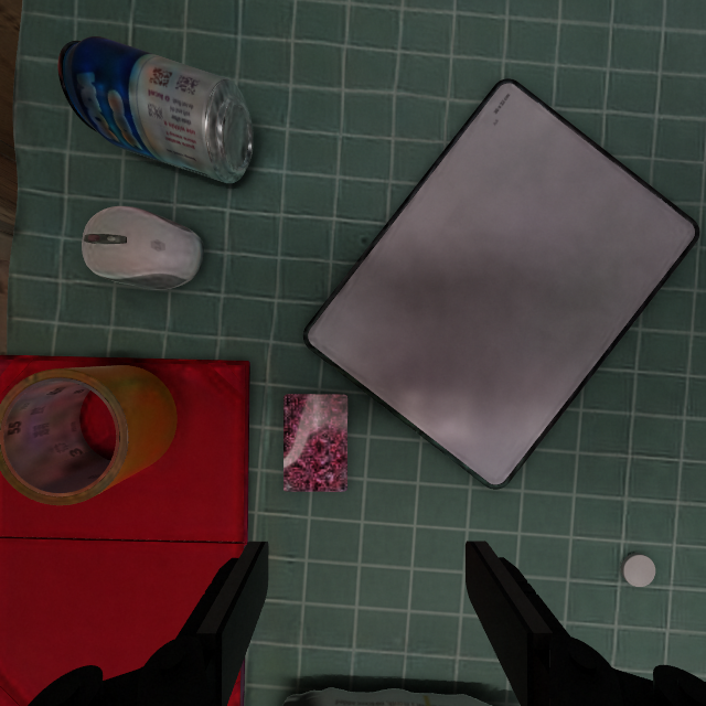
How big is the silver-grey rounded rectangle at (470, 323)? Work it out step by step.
Physical size ≈ 30.2 cm
Opposite edges: (397, 417), (605, 150)
Size in pixels = √((605 - 397)² + (417 - 150)²) = 338 px
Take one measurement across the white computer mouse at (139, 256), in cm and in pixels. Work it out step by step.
Physical size ≈ 6.2 cm
Opposite edges: (132, 286), (151, 211)
Size in pixels = √((151 - 132)² + (286 - 211)²) = 77 px
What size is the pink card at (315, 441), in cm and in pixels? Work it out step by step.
Physical size ≈ 8.7 cm
Opposite edges: (315, 394), (315, 491)
Size in pixels = 491 - 394 = 97 px
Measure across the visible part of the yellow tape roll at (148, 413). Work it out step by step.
Physical size ≈ 9.0 cm
Opposite edges: (84, 367), (91, 497)
Size in pixels = √((91 - 84)² + (497 - 367)²) = 130 px
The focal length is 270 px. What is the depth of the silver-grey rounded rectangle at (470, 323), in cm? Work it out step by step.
Depth = focal length × physical size / size in pixels = 270 × 30.2 / 338 = 24.1 cm
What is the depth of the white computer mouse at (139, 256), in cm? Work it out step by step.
Depth = focal length × physical size / size in pixels = 270 × 6.2 / 77 = 21.7 cm
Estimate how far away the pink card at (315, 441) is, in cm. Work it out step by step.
Depth = focal length × physical size / size in pixels = 270 × 8.7 / 97 = 24.2 cm
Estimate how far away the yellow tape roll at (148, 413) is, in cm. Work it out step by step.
Depth = focal length × physical size / size in pixels = 270 × 9.0 / 130 = 18.7 cm
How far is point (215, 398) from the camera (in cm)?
23.7
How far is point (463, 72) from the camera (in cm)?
24.3
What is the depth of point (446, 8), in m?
0.243
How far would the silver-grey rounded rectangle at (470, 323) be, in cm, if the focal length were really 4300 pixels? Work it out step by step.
Depth = focal length × physical size / size in pixels = 4300 × 30.2 / 338 = 384.2 cm
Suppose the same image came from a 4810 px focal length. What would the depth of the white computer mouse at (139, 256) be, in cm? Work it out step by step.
Depth = focal length × physical size / size in pixels = 4810 × 6.2 / 77 = 387.3 cm
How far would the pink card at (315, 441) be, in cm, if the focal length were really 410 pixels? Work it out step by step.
Depth = focal length × physical size / size in pixels = 410 × 8.7 / 97 = 36.8 cm
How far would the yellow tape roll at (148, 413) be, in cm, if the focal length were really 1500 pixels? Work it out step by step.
Depth = focal length × physical size / size in pixels = 1500 × 9.0 / 130 = 103.8 cm
